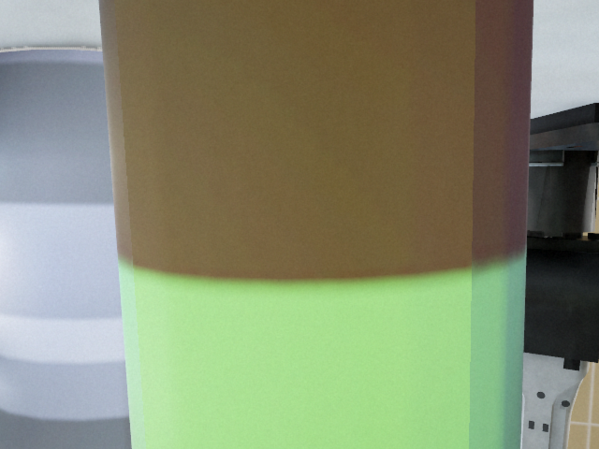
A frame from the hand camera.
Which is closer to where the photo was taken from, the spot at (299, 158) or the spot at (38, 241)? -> Checking the spot at (299, 158) against the spot at (38, 241), the one with less depth is the spot at (299, 158).
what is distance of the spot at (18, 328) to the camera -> The picture puts the spot at (18, 328) at a depth of 0.175 m.
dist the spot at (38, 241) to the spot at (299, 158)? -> A straight line from the spot at (38, 241) to the spot at (299, 158) would be 0.155 m long.
